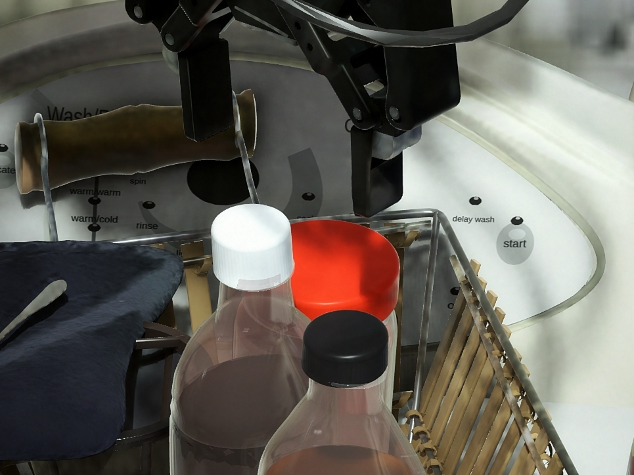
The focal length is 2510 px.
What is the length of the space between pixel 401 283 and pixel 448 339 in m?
0.036

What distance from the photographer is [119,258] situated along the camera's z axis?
3.591 ft

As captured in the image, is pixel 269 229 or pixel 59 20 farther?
pixel 59 20

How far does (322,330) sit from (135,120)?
30.9 centimetres

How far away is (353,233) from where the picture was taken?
1.047m

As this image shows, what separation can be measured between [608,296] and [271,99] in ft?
0.593

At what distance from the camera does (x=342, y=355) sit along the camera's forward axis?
0.852 meters

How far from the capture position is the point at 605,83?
153.5cm

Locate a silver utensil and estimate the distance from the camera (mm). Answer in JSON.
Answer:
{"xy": [56, 286], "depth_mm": 1049}

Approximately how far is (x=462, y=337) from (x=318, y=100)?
13.7 centimetres

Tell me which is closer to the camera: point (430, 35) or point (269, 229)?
point (430, 35)

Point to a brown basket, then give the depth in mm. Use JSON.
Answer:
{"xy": [450, 447], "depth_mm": 1100}

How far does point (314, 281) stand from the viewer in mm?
1019

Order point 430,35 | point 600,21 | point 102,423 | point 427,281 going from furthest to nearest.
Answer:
point 600,21 > point 427,281 > point 102,423 > point 430,35

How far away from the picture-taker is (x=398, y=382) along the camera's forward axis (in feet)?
3.756

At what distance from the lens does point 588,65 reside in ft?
5.017

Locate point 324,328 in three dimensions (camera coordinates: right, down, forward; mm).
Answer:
(2, 31, 865)

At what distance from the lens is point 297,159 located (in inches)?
45.94

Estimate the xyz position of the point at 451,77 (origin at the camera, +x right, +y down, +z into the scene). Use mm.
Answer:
(48, -57, 894)
